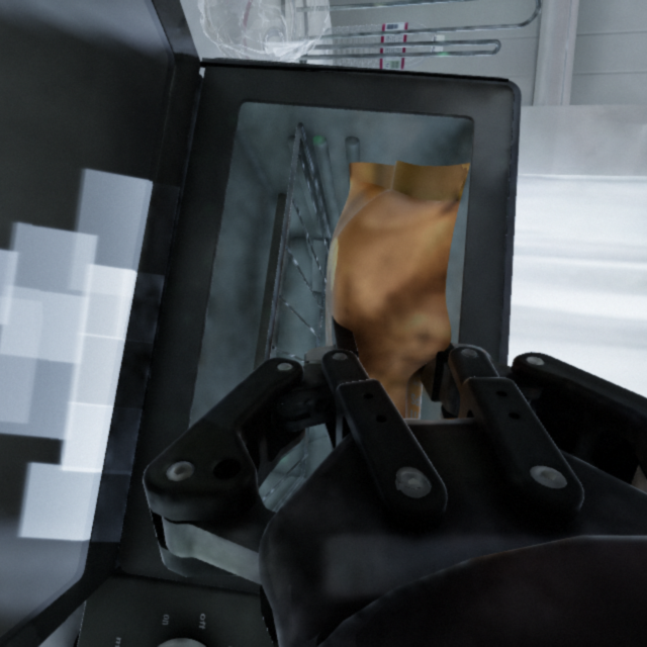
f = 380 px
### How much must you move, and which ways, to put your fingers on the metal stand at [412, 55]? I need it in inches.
4 inches right, then 7 inches up, then 14 inches forward

